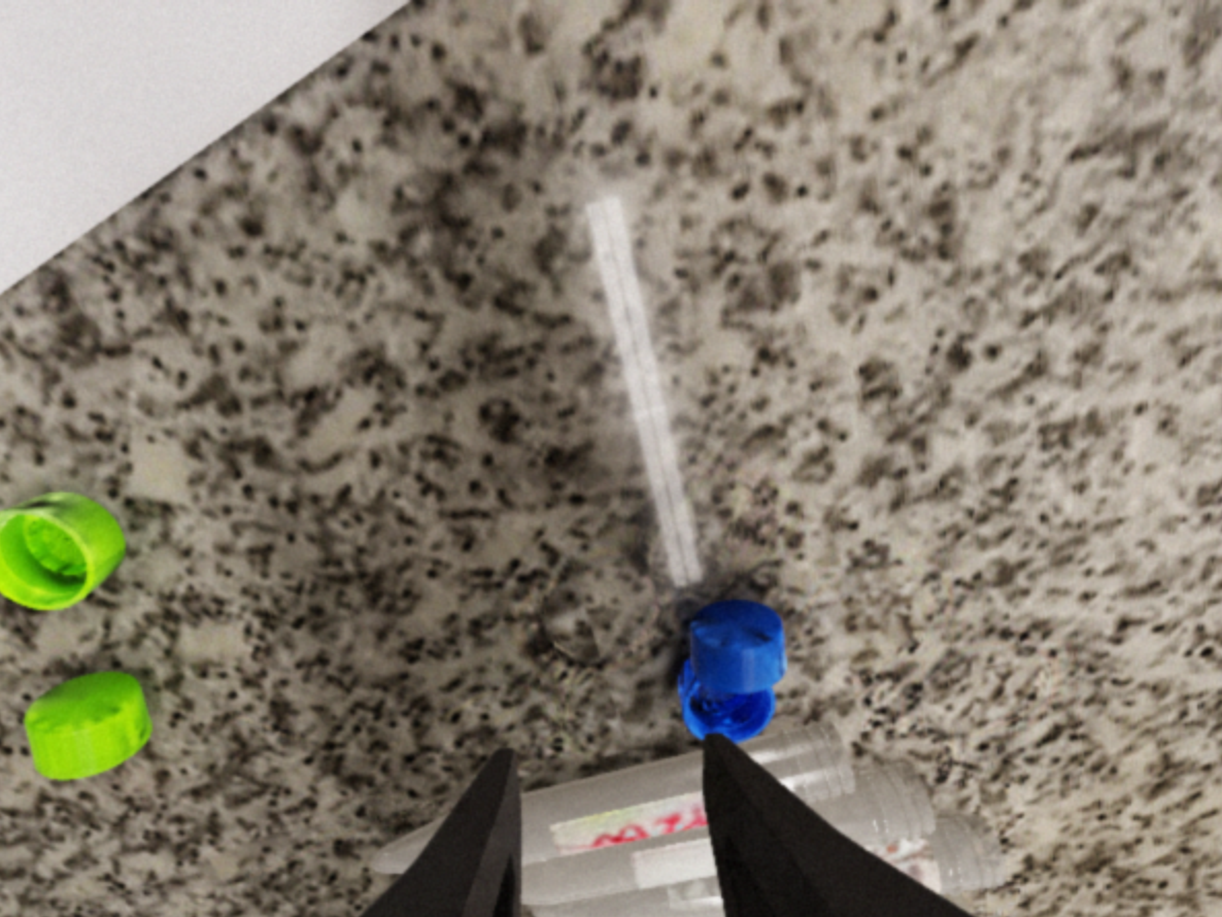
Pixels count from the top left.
How wide does the blue cap at [728, 664] measure? No need to be exact.
approx. 0.02 meters

Give me the range from the camera to the green cap at [81, 718]. No need to be exact.
approx. 0.13 meters

